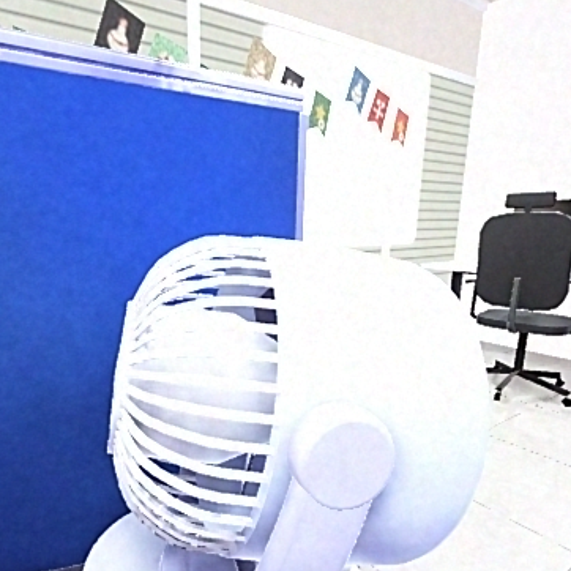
(1) Which object has the greater depth, the surface at (298,226) or the surface at (234,507)? Reply in plain English.
Solution: The surface at (298,226) is further.
(2) What's the straight distance from the surface at (319,426) over to the surface at (298,226)? (in centimeters) Reply in plain English.
Solution: I'd say 30 centimetres.
(3) Which is nearest the camera out of the surface at (319,426) and the surface at (3,346)? Reply in plain English.
Solution: I'd say the surface at (319,426).
